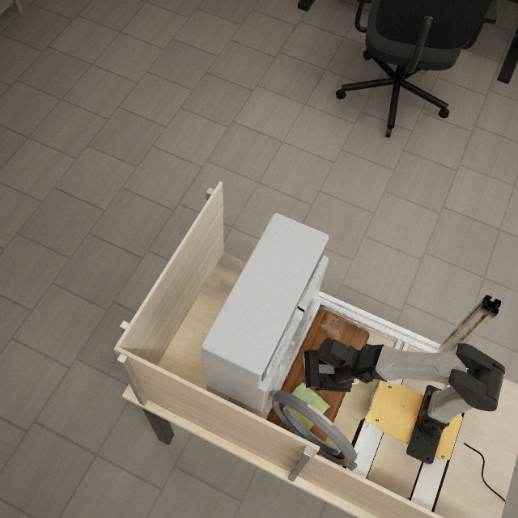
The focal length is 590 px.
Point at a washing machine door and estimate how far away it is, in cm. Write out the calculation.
Position in the image: (340, 447)
Edge pixels: (272, 394), (356, 463)
Span in the image = √((356 - 272)² + (463 - 394)²) = 109 px
True span ≈ 24.9 cm
Distance = focal length × true span / span in the image = 590 × 24.9 / 109 = 134.8 cm
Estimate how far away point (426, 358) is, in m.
1.248
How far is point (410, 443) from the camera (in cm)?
152.5
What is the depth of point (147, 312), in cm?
153.4
